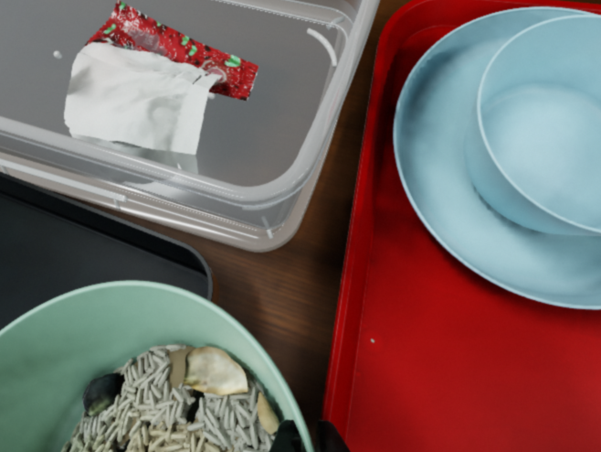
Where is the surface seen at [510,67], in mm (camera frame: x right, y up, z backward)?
(121, 92, -208)

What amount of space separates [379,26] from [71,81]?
20.9cm

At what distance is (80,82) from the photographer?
193mm

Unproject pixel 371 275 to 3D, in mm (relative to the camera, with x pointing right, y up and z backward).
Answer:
(42, -30, -210)

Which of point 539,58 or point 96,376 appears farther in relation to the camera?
point 539,58

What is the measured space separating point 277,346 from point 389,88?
0.18 m

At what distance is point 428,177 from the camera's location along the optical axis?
221 mm

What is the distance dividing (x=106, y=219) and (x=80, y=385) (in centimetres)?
8.7

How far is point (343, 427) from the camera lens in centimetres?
18.8

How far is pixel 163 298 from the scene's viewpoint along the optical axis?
0.10 m

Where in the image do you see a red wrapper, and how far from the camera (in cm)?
[237, 75], 22.7 cm

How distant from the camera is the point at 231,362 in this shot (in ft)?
0.40

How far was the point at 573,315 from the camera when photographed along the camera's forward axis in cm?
20.3

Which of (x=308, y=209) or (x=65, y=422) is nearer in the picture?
(x=65, y=422)

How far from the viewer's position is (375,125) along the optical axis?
0.720 feet

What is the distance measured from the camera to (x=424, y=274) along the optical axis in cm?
21.0

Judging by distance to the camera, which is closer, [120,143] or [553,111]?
[120,143]

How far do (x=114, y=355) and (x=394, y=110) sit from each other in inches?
8.37
